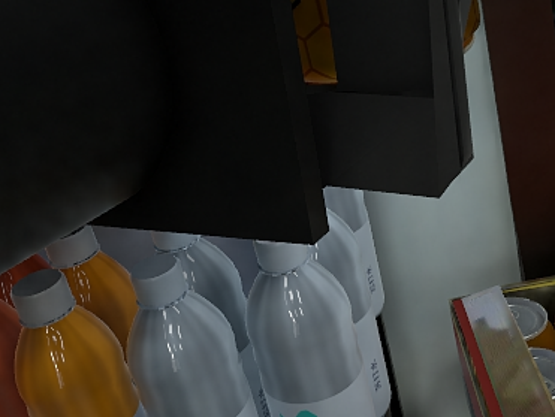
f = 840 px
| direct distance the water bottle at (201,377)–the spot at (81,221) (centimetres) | 36.1 |
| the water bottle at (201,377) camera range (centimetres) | 49.1 |
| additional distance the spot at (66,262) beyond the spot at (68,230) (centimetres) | 40.5 |
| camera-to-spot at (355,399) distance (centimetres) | 52.1 |
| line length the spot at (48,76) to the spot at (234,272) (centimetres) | 45.1 |
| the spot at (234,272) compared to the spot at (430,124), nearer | spot at (430,124) |
